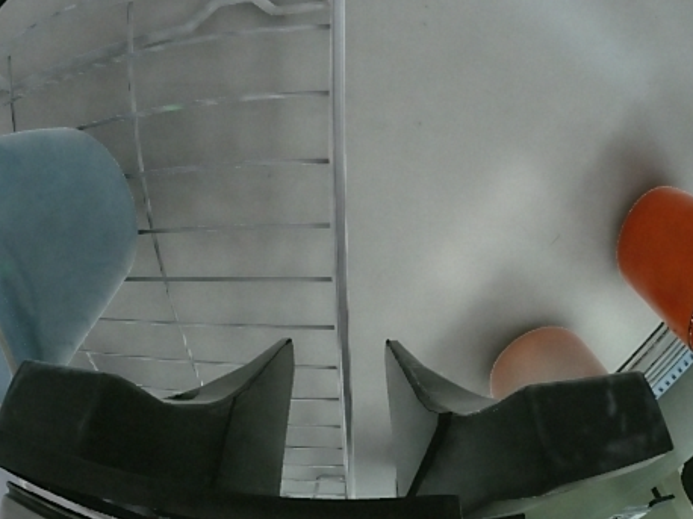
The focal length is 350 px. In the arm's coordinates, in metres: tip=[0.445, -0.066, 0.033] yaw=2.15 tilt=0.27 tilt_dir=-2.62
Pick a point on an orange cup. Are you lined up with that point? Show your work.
Orange cup: at (683, 276)
Going straight down, the gripper lands at: (339, 319)
Gap right in the image ≈ 0.184 m
Gap up in the image ≈ 0.031 m
Image right, in the arm's axes = (cos(yaw), sin(yaw)) = (cos(2.15), sin(2.15)) = (-0.547, 0.837)
Image up, in the arm's axes = (-sin(yaw), cos(yaw)) = (-0.837, -0.547)
Move = gap right × image right + gap up × image up = 0.184 × (-0.547, 0.837) + 0.031 × (-0.837, -0.547) = (-0.127, 0.137) m
Goal = tip + move = (0.445, -0.066) + (-0.127, 0.137) = (0.318, 0.071) m
Length of the move = √((-0.127)² + 0.137²) = 0.187 m
Lined up (within 0.02 m)? 0.187 ≥ 0.02, so no
